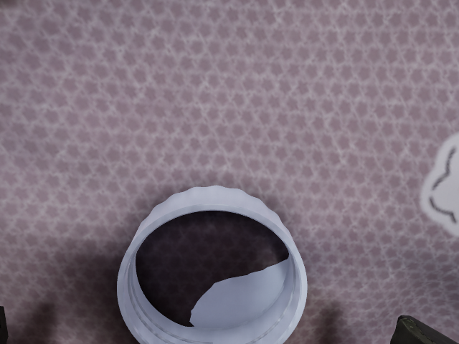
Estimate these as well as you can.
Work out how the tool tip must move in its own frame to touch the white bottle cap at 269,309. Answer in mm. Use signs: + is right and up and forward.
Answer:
[20, -20, 30]
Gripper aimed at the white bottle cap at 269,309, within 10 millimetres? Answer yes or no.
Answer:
no
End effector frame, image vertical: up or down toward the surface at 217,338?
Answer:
down
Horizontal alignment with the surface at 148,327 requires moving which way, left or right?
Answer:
left
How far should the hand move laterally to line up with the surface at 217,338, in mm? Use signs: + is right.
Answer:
4
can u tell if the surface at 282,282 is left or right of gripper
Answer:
right
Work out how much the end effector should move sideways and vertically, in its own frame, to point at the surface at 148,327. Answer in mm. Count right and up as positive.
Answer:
[-16, -16]
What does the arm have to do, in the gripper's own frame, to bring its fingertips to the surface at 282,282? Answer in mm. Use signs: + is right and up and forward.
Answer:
[24, -12, 32]
